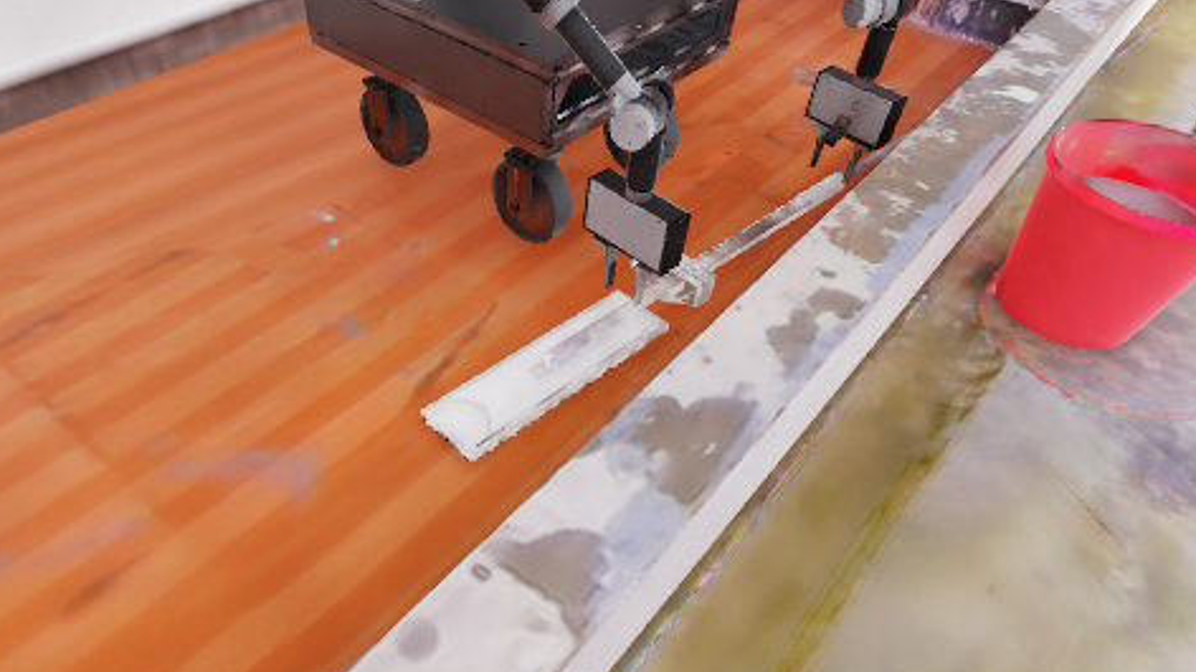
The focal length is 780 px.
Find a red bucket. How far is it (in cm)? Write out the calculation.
Position in the image: (1075, 244)
Opposite edges: (1101, 349), (1180, 132)
Apparent span = √((1180 - 1101)² + (349 - 132)²) = 231 px
Physical span ≈ 35.3 cm
Distance = focal length · physical span / apparent span = 780 · 35.3 / 231 = 119.2 cm
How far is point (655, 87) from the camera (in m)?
0.942
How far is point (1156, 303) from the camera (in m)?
1.181
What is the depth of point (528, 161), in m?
1.244
